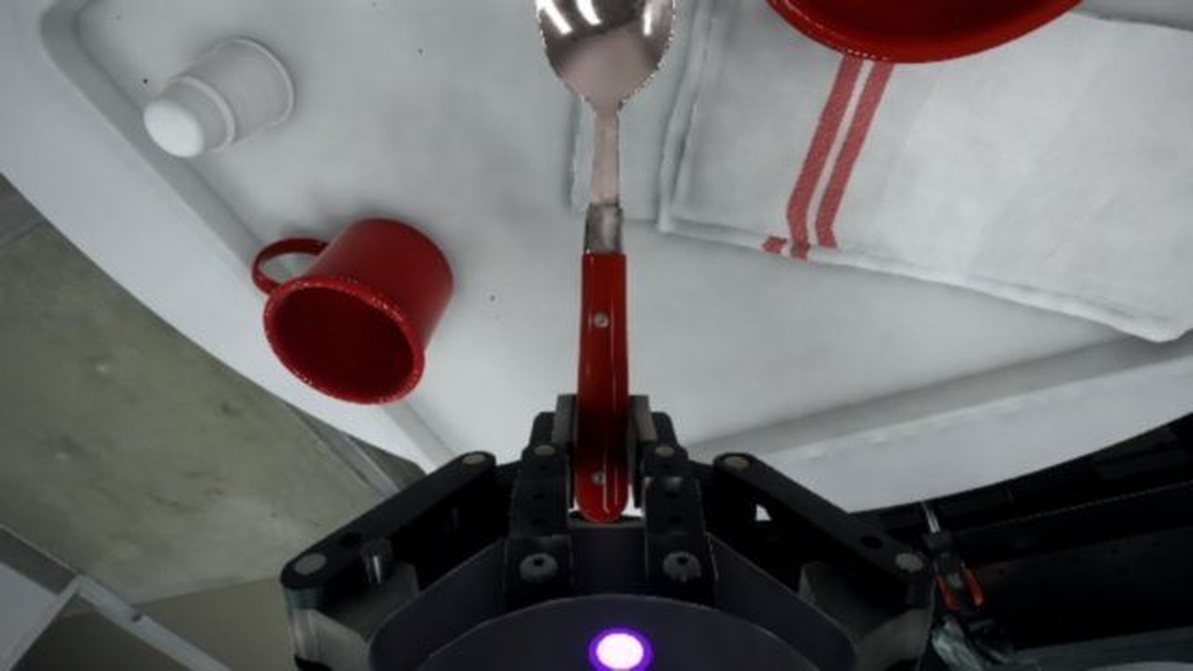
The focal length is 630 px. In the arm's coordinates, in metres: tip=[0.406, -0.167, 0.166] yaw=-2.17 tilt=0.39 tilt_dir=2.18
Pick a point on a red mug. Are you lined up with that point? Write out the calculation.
Red mug: pixel (392, 314)
Going straight down, the gripper lands at: (644, 190)
Error right in the picture ≈ -0.125 m
Error up in the picture ≈ -0.043 m
Picture right, in the arm's axes = (cos(yaw), sin(yaw)) = (cos(-2.17), sin(-2.17)) = (-0.564, -0.826)
Picture up, in the arm's axes = (-sin(yaw), cos(yaw)) = (0.826, -0.564)
Move = error right × picture right + error up × picture up = -0.125 × (-0.564, -0.826) + (-0.043) × (0.826, -0.564) = (0.035, 0.128) m
New position = tip + move = (0.406, -0.167) + (0.035, 0.128) = (0.441, -0.039) m
Distance to move = √(0.035² + 0.128²) = 0.133 m
Lined up (within 0.02 m)? 0.133 ≥ 0.02, so no
